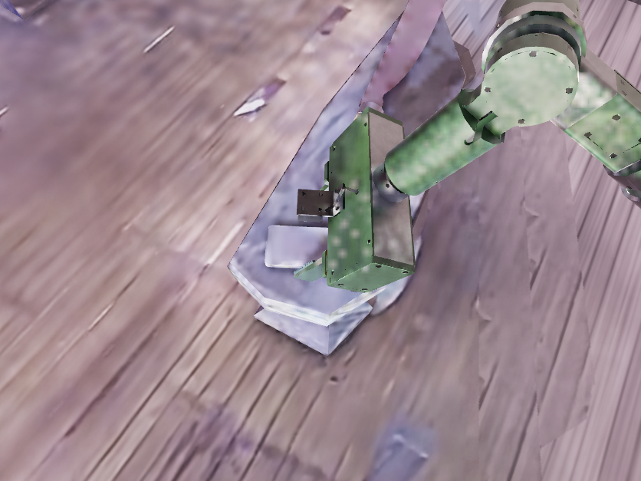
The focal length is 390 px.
depth at the machete at column 426, row 1:
67.4 centimeters
Euclidean point column 226, row 133–the machete at column 426, row 1:
42.0 centimeters
point column 90, row 117 distance to camera:
68.8 centimeters
depth of point column 226, row 133:
68.0 centimeters
camera-to-point column 607, row 22 distance:
82.4 centimeters
point column 351, row 144 distance from lens:
37.1 centimeters
